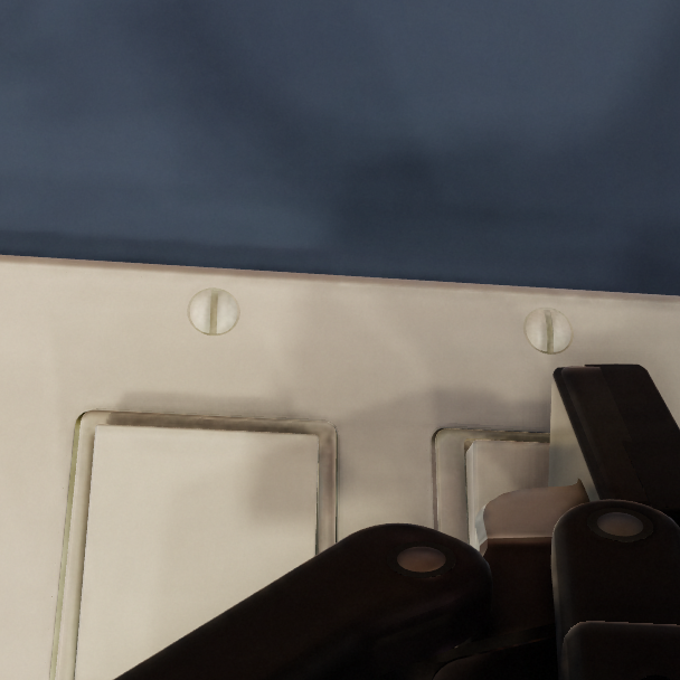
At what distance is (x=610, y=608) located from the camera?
110 mm

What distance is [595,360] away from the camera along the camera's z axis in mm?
187

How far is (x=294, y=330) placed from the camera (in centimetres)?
18.3

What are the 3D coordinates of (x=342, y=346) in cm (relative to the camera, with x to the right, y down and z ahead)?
(0.0, 0.1, 18.3)

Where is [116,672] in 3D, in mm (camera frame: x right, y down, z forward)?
(-26, 39, 161)

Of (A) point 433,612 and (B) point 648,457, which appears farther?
(B) point 648,457

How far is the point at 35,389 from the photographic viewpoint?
0.17 metres

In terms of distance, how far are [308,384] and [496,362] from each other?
0.03m

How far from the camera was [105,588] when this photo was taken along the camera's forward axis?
0.534 ft

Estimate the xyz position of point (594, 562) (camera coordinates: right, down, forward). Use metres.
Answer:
(0.022, 0.019, 0.117)

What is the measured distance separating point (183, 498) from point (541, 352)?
5.3 centimetres

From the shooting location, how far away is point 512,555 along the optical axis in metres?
0.13

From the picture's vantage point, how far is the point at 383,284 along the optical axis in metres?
0.19

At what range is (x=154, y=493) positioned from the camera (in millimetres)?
167

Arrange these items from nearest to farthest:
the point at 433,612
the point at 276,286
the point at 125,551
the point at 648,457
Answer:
the point at 433,612 → the point at 648,457 → the point at 125,551 → the point at 276,286

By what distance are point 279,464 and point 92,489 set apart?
2.3 cm

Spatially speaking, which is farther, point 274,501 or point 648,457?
point 274,501

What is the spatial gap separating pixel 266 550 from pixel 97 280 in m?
0.04

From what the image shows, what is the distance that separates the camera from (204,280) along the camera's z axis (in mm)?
184

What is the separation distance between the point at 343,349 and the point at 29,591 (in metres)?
0.05

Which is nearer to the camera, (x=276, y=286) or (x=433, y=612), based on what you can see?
(x=433, y=612)

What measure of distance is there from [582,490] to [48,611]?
0.216 ft

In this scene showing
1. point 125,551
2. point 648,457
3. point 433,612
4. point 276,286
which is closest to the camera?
point 433,612
